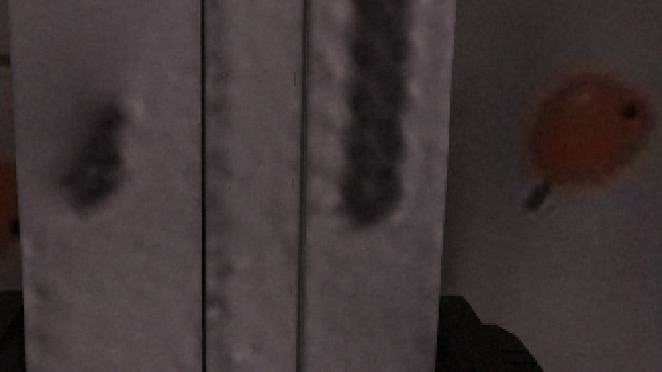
Of the spot at pixel column 351, row 151 and the spot at pixel column 555, row 237, nearest the camera position is the spot at pixel column 351, row 151.
The camera sees the spot at pixel column 114, row 212 at a depth of 12.7 cm.
The estimated depth of the spot at pixel column 461, row 310 from the camera is 14.2 cm.
The distance of the spot at pixel column 114, row 212 from the spot at pixel column 655, row 36 is about 10.0 cm.
Between the spot at pixel column 655, row 36 and the spot at pixel column 226, row 51, the object deeper in the scene is the spot at pixel column 655, row 36.
In camera coordinates, the spot at pixel column 128, row 38 has a depth of 12.1 cm.
Measured point to point, the spot at pixel column 226, row 51 and the spot at pixel column 351, row 151 are 2.2 cm apart.
